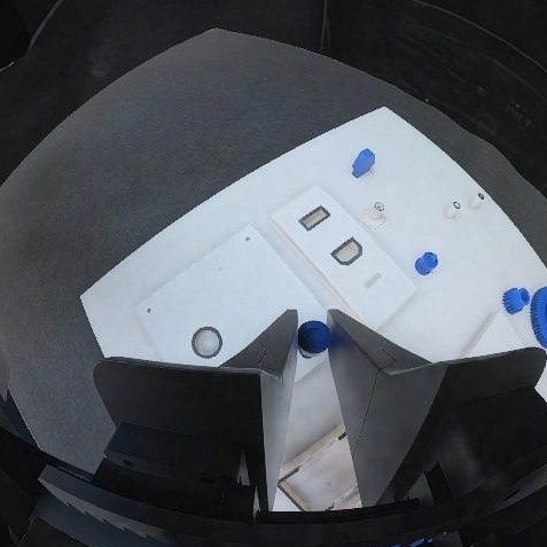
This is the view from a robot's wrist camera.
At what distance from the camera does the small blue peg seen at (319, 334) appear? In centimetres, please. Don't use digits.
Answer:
ten centimetres
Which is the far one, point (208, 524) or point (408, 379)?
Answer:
point (408, 379)
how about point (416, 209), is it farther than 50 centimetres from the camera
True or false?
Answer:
false
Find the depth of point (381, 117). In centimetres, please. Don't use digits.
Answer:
twenty-six centimetres
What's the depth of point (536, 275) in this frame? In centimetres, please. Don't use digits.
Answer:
nineteen centimetres
